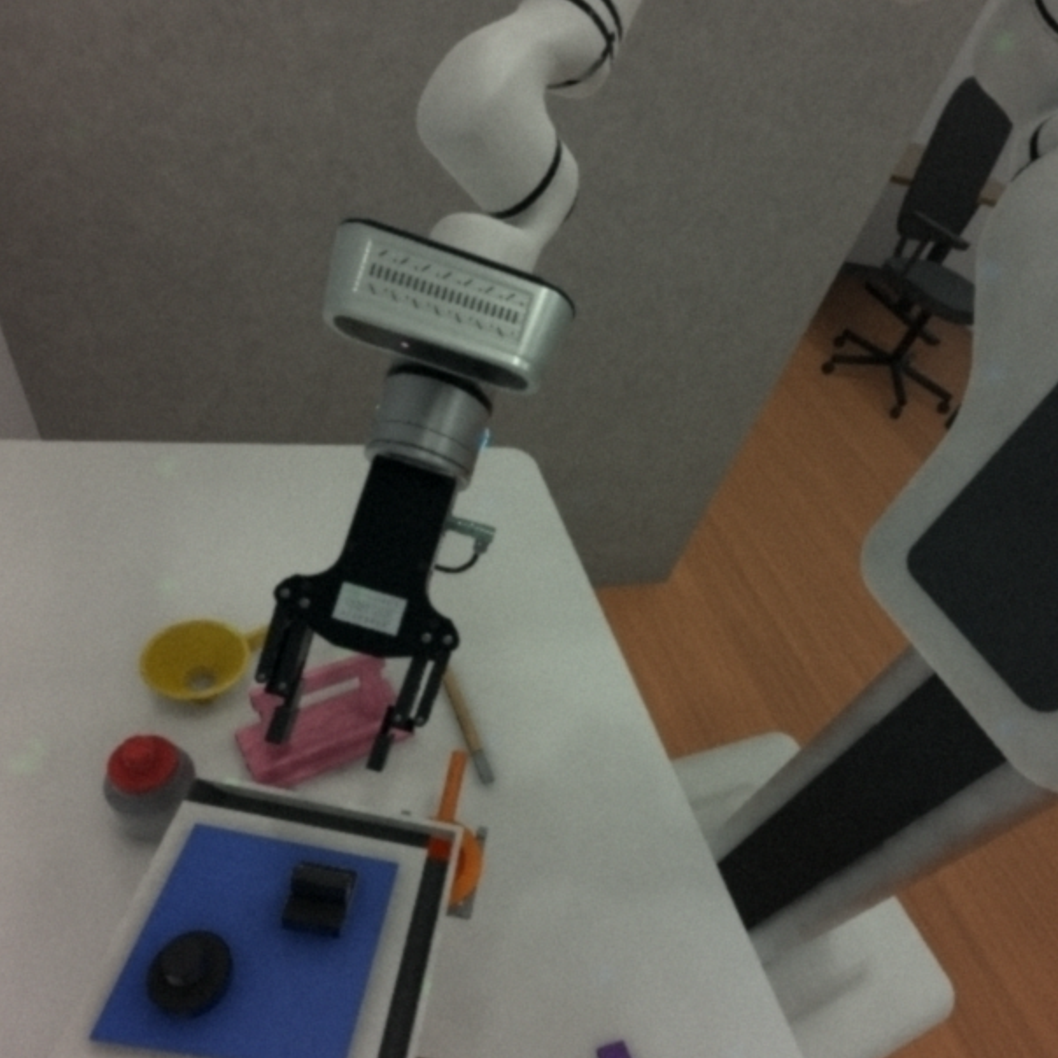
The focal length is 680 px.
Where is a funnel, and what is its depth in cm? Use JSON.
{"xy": [183, 663], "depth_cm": 53.3}
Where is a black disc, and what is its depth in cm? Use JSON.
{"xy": [198, 969], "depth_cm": 27.8}
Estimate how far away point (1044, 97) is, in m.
0.390
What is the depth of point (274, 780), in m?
0.508
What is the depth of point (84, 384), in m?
0.993
